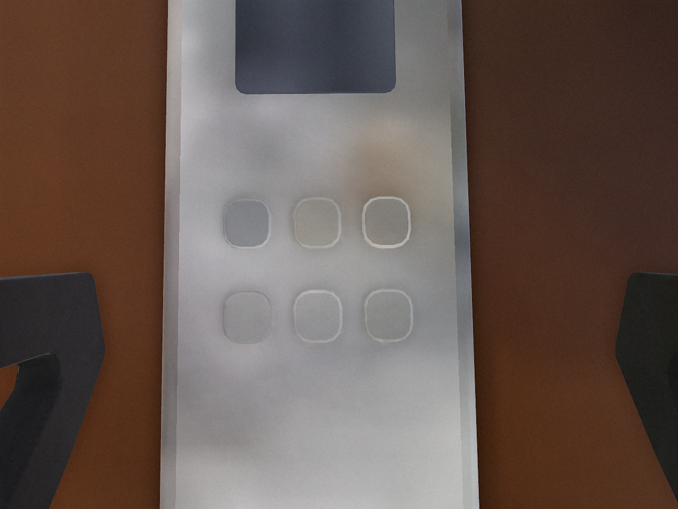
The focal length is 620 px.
In this image, which is closer: pixel [62, 358] or pixel [210, 48]? Reply in plain English.
Answer: Of pixel [62, 358] and pixel [210, 48], the lower depth value goes to pixel [62, 358].
Could you estimate how far pixel [473, 436] is from the camera? Reply in plain English.
Answer: Looking through the camera, pixel [473, 436] is about 104 mm away.
At what distance from the camera does pixel [425, 484] appear? Reply in plain English.
Answer: The distance from the camera to pixel [425, 484] is 103 mm.
What is the direct line distance between pixel [176, 222] and pixel [283, 463]? Reply in plain English.
Answer: Pixel [176, 222] and pixel [283, 463] sit about 45 mm from each other.
What is the depth value of pixel [176, 222]? Reply in plain English.
Answer: In this image, the depth of pixel [176, 222] is roughly 107 mm.
Estimate depth: pixel [431, 221]. Reply in plain English.
Answer: Looking through the camera, pixel [431, 221] is about 107 mm away.
Distance of pixel [283, 463] from the lens? Reply in plain English.
Answer: The distance from the camera to pixel [283, 463] is 103 mm.
Please compute the straight-line distance between pixel [210, 48] and pixel [473, 436]. Reply in plain English.
Answer: The vector from pixel [210, 48] to pixel [473, 436] has a length of 82 mm.
